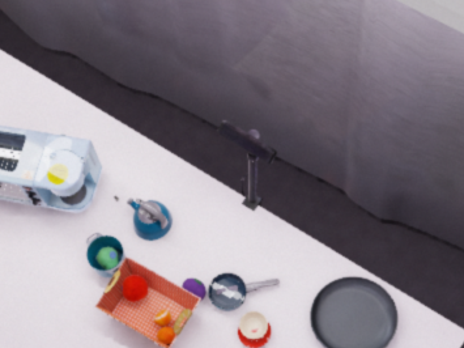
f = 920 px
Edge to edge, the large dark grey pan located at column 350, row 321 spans 0.8 feet.
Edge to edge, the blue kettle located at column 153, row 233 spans 0.4 feet.
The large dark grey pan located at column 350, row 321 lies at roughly 8.7 feet from the camera.
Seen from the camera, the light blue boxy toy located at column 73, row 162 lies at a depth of 9.1 feet.
